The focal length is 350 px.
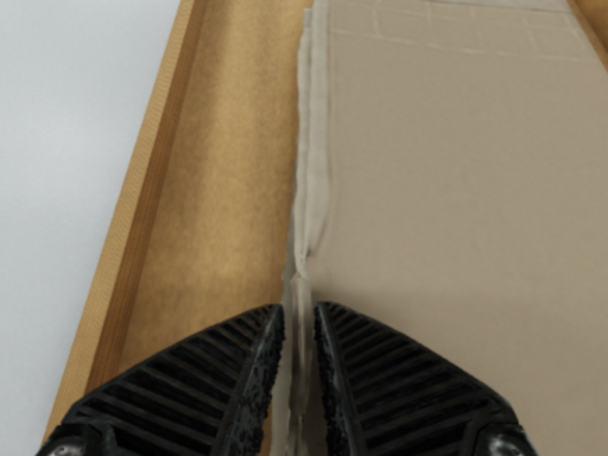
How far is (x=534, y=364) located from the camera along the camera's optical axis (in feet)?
0.361

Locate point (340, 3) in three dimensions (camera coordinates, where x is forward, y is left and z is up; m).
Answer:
(0.193, -0.021, 0.129)

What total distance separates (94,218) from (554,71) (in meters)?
0.244

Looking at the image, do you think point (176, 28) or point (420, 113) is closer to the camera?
point (420, 113)

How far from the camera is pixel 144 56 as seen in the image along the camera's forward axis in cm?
21.7

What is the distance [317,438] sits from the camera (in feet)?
0.316

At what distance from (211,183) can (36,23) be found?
0.192m

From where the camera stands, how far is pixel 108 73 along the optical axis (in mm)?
211

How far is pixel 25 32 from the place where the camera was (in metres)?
0.230

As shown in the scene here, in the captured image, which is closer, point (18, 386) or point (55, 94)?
point (18, 386)

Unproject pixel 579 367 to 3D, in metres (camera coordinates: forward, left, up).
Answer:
(0.111, -0.086, -0.043)

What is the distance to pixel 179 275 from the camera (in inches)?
5.72

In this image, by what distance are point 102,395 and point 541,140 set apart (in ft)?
0.605

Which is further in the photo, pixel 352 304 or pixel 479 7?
pixel 479 7

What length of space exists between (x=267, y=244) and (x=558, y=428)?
11.1 centimetres

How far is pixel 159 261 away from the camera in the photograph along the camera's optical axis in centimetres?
14.8

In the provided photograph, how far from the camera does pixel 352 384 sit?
0.067 metres
